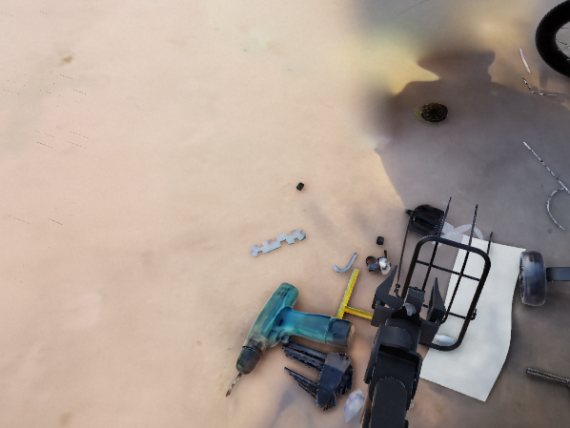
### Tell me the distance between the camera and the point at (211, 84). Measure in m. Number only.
1.46

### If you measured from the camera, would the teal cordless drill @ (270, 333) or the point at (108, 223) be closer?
teal cordless drill @ (270, 333)

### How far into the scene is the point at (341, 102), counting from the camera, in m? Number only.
1.29

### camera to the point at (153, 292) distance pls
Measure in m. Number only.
1.07

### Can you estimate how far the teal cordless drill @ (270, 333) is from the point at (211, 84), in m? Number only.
0.87

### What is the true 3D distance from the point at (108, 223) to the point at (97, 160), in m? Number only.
0.24

